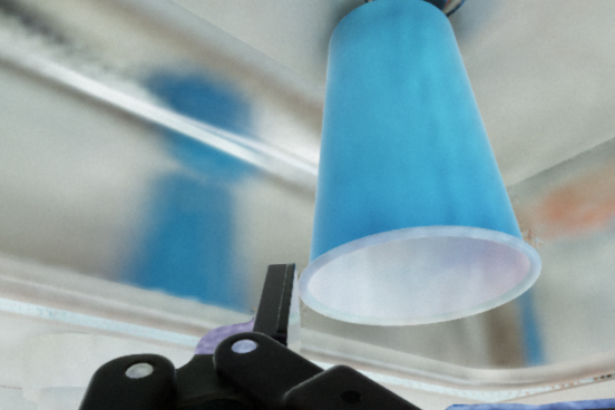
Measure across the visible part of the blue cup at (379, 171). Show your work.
Real span ≈ 12.8 cm
Opposite edges: (329, 41), (437, 321)
Span in pixels = √((437 - 329)² + (321 - 41)²) = 300 px
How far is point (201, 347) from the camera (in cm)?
12.7
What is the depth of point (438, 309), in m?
0.268
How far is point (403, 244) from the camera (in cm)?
27.9
